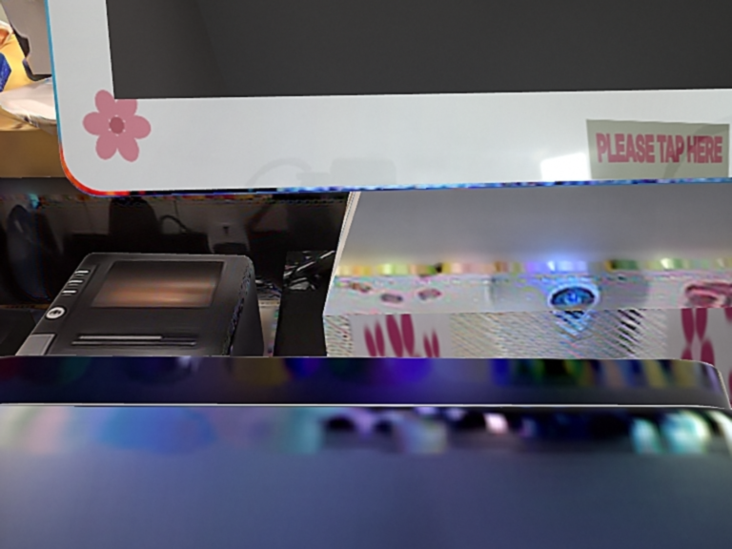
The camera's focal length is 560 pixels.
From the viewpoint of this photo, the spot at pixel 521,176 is 177 mm away.
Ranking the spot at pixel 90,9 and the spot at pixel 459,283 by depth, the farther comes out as the spot at pixel 459,283.
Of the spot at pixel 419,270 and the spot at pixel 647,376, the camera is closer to the spot at pixel 647,376.
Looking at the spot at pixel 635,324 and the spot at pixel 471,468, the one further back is the spot at pixel 635,324.
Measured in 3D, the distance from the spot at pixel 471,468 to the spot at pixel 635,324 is 217 mm.
